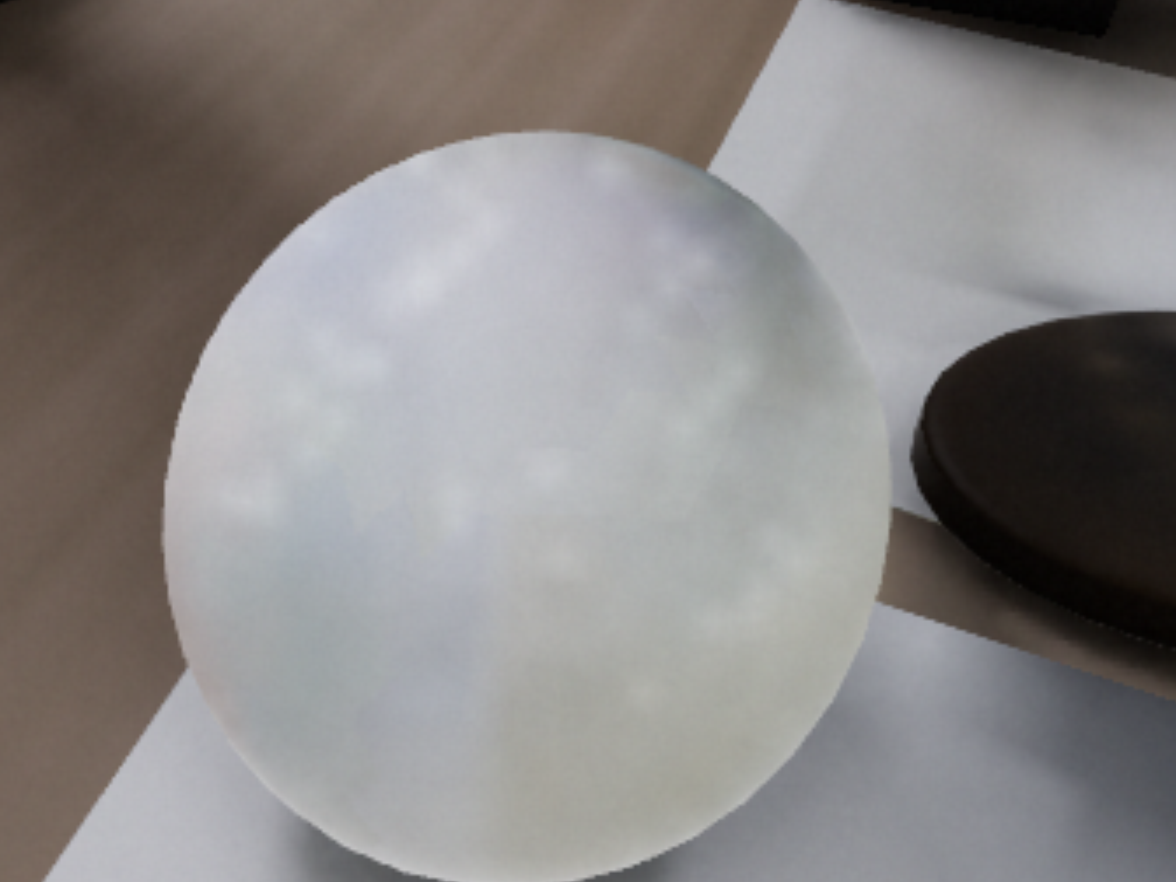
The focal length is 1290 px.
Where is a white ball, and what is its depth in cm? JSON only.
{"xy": [659, 463], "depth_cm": 9.6}
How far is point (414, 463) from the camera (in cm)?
9.6
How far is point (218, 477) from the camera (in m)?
0.105
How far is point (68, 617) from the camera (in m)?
0.153
